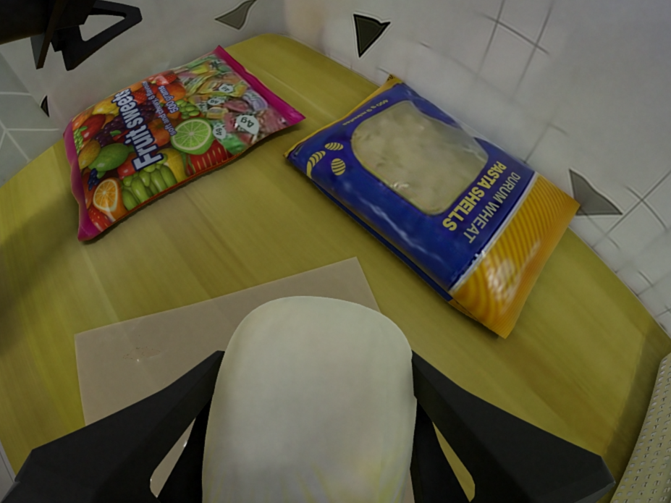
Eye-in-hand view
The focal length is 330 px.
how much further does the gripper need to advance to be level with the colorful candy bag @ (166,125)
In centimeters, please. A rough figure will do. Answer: The colorful candy bag @ (166,125) is 24 centimeters ahead.
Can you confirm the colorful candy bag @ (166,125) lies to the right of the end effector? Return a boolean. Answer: False
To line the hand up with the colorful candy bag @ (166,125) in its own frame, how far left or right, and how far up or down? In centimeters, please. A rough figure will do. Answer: The in-plane displacement from the gripper axis to the colorful candy bag @ (166,125) amounts to 16 centimeters left and 7 centimeters up.
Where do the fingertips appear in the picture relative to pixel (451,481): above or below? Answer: In the picture, the fingertips are above pixel (451,481).
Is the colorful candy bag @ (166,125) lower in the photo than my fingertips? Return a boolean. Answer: False.
